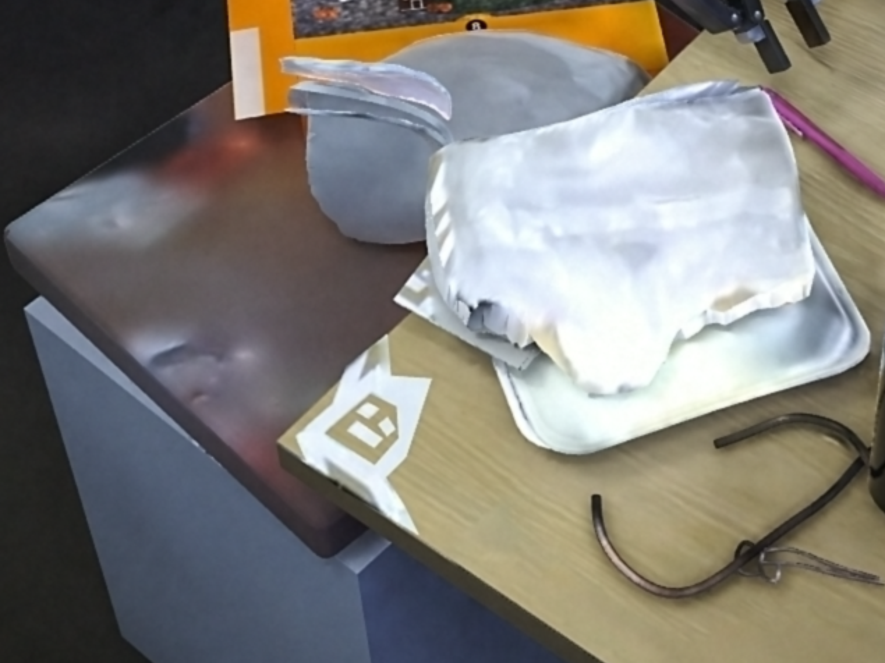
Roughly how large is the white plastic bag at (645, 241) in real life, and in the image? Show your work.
Actual size ≈ 24.0 cm
Endpoints: (439, 291), (802, 203)
Size in pixels = √((802 − 439)² + (291 − 203)²) = 374 px
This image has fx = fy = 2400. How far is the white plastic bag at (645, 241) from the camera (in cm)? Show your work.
Distance from the camera = focal length × actual size / size in pixels = 2400 × 24.0 / 374 = 154.0 cm
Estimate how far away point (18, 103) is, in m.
2.797
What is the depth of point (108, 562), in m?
2.183
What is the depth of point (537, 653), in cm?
208.9
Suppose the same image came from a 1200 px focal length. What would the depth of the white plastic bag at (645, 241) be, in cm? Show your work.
Distance from the camera = focal length × actual size / size in pixels = 1200 × 24.0 / 374 = 77.0 cm
